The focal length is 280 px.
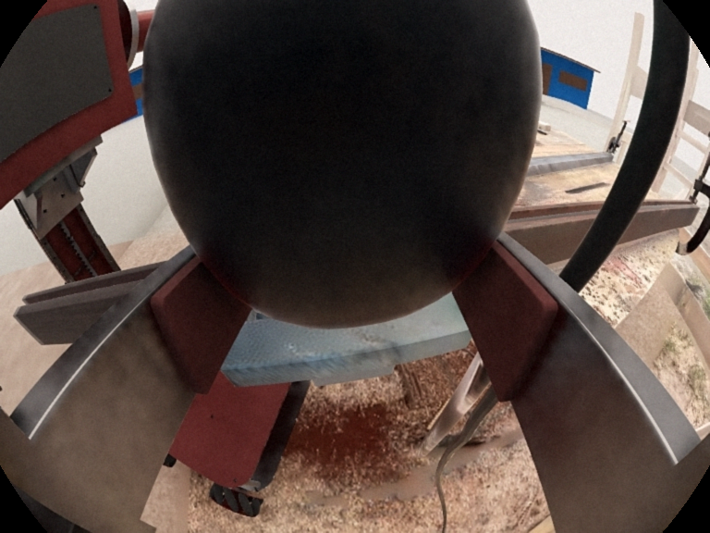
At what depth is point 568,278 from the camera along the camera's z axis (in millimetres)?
63

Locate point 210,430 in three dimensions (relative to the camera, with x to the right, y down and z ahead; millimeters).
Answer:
(-401, 455, 613)

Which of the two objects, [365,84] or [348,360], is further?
[348,360]

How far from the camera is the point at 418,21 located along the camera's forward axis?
0.066 feet

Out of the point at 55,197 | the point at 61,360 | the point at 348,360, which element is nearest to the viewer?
the point at 61,360

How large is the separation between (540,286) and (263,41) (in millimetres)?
50

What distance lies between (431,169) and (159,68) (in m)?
0.035

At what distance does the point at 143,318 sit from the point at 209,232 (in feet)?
0.058

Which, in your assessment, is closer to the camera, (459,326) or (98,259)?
(459,326)

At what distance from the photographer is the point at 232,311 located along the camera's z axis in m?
0.062

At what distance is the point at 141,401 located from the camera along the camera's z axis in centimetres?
3.1

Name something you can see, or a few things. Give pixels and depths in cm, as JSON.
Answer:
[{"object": "dark cord", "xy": [470, 428], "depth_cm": 15.1}, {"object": "grey metal bar", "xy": [569, 163], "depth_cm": 51.4}]

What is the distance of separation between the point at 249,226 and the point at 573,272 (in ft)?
0.256

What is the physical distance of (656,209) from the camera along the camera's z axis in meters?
0.291

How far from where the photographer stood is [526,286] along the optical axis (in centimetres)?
4.0

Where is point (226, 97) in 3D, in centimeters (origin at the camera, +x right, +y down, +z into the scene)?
(-1.3, -1.7, 2.3)

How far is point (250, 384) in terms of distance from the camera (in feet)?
0.415

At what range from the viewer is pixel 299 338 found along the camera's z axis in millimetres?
128
